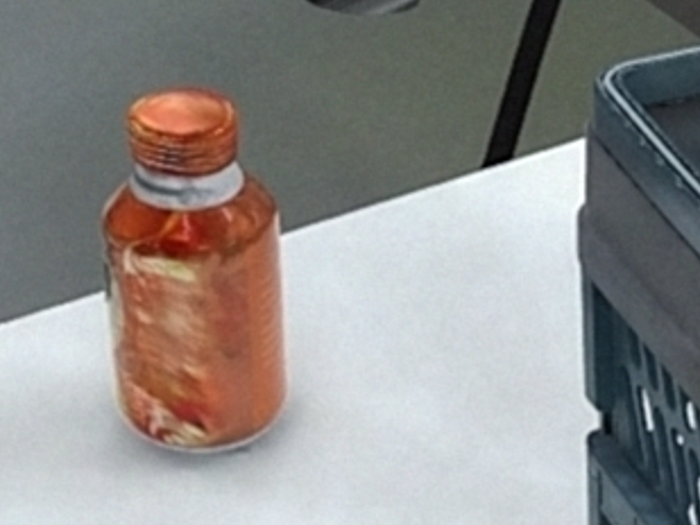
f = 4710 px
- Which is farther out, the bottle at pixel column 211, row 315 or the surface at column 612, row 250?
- the bottle at pixel column 211, row 315
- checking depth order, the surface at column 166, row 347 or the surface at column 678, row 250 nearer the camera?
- the surface at column 678, row 250
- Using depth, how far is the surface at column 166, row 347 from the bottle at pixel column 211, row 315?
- 0.02 meters
